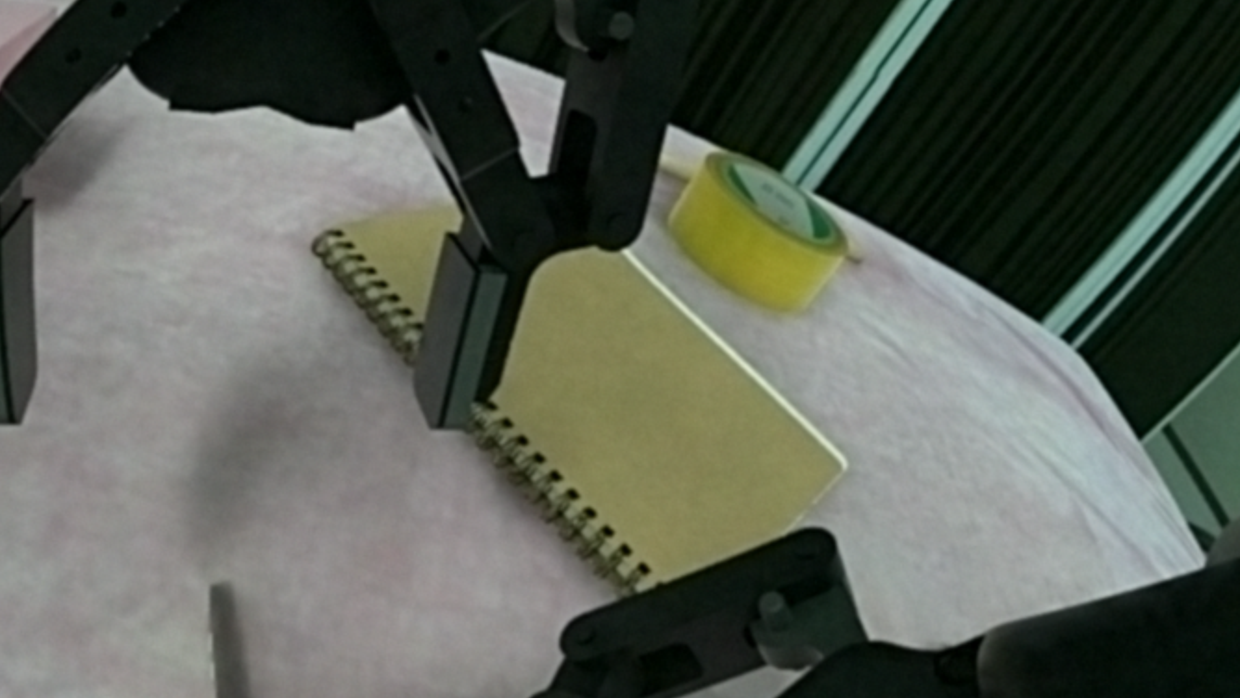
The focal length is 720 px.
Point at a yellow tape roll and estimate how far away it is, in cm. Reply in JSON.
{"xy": [715, 229], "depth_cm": 40.0}
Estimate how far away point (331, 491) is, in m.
0.202
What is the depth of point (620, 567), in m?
0.234
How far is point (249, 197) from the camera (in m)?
0.268
